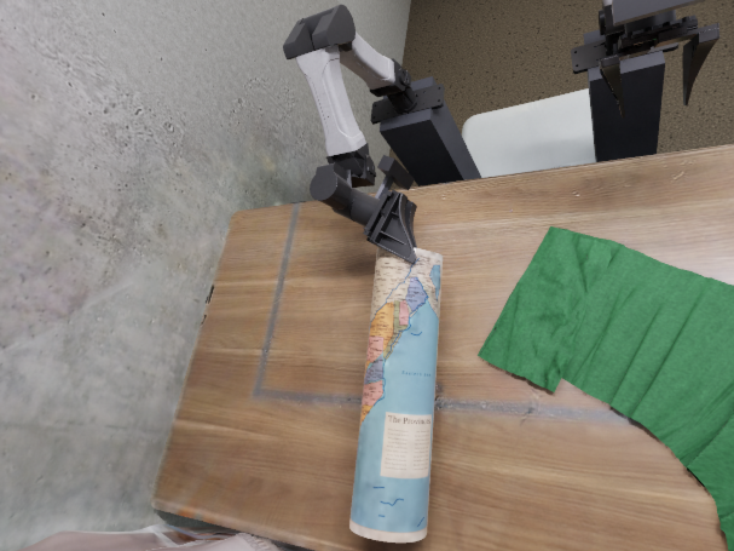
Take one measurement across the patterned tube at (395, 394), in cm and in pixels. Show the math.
Real size ≈ 11.9 cm
Opposite edges: (362, 391), (435, 398)
Apparent size = √((435 - 362)² + (398 - 391)²) = 73 px
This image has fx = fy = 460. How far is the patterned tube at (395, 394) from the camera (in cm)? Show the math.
Depth = focal length × real size / apparent size = 460 × 11.9 / 73 = 75.0 cm
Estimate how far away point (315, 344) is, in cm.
98.9
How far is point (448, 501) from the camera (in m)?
0.75
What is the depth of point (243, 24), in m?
1.38
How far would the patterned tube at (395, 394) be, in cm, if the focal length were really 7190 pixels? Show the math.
Depth = focal length × real size / apparent size = 7190 × 11.9 / 73 = 1172.1 cm
